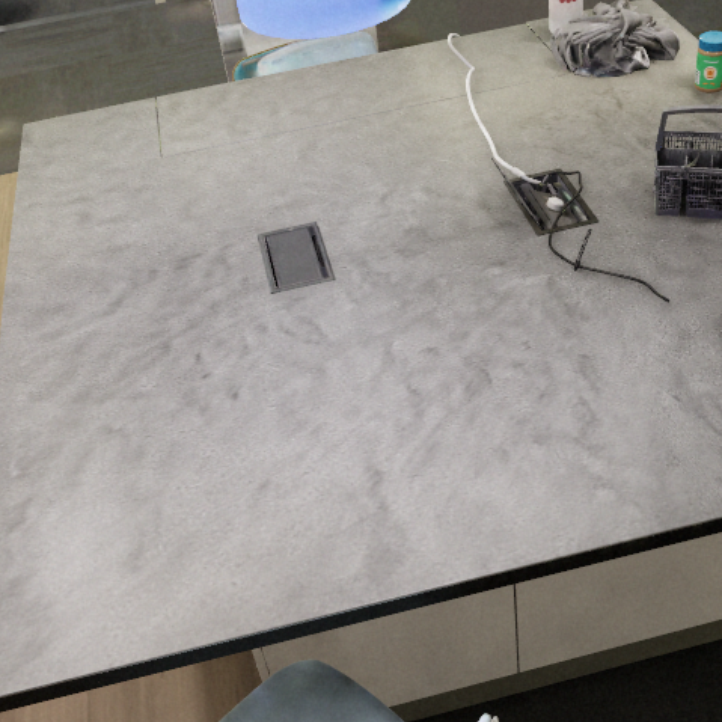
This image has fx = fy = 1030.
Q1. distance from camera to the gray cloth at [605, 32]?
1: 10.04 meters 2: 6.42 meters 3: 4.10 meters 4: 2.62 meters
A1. 4

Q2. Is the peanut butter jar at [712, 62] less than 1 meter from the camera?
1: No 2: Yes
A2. 1

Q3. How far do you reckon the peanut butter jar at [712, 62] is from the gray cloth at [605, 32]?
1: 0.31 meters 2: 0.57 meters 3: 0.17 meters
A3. 1

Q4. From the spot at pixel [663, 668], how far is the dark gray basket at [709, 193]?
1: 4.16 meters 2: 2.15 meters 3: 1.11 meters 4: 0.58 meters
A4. 3

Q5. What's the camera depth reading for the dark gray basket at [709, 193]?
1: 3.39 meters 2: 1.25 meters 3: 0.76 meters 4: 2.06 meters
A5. 4

